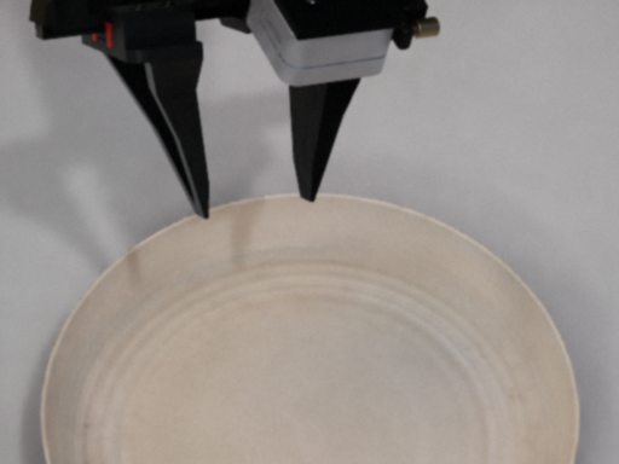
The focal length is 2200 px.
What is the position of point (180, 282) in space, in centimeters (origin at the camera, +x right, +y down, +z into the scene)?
(-5.9, 2.3, 100.2)

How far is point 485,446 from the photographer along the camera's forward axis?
0.951m

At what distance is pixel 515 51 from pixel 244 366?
0.805 ft

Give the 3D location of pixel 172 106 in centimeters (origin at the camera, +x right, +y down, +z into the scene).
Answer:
(-5.3, -4.8, 85.0)

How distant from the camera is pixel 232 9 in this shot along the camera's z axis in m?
0.862

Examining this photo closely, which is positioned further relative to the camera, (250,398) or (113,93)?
(113,93)

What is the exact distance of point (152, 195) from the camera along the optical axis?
1.055 m

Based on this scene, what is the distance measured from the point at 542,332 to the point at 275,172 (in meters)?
0.171

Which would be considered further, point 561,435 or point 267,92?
point 267,92

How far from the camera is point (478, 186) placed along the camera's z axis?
1.060 m

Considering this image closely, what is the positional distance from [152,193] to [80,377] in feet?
0.410

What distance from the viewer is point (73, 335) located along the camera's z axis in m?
0.961

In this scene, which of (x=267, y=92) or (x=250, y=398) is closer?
(x=250, y=398)

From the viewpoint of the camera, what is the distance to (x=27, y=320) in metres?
1.007

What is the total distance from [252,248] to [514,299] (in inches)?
4.88

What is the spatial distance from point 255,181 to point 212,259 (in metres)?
0.067

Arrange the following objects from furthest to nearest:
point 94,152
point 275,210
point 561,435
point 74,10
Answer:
1. point 94,152
2. point 275,210
3. point 561,435
4. point 74,10

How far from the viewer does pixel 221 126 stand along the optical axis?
3.552 feet

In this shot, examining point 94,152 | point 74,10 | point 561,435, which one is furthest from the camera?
point 94,152

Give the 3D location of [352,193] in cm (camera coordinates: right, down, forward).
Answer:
(2.1, -1.8, 105.6)

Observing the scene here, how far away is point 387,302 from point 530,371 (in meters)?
0.074

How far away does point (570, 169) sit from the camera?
1067 mm

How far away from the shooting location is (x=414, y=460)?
0.946 meters
